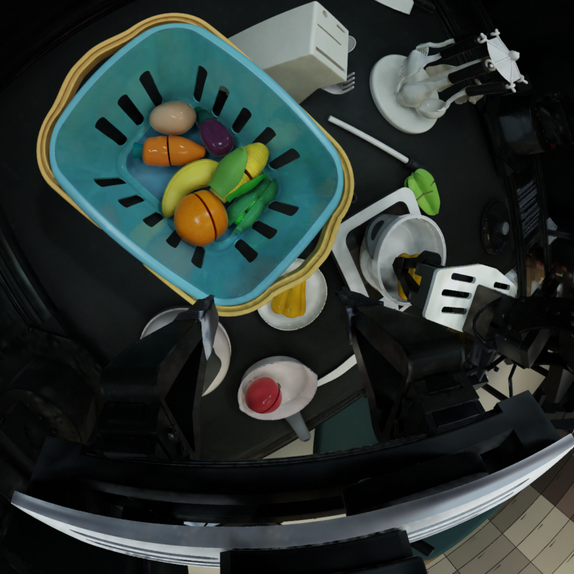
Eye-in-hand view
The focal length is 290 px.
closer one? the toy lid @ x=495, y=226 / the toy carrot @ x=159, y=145 The toy carrot.
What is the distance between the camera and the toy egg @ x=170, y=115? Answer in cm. About 25.3 centimeters.
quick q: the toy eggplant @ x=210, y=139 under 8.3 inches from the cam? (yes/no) No.
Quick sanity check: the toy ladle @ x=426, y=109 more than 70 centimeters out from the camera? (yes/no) No.
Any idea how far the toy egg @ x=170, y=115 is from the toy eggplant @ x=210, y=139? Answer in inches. About 2.1 inches.
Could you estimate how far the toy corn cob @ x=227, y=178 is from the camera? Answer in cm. About 27.5 centimeters.
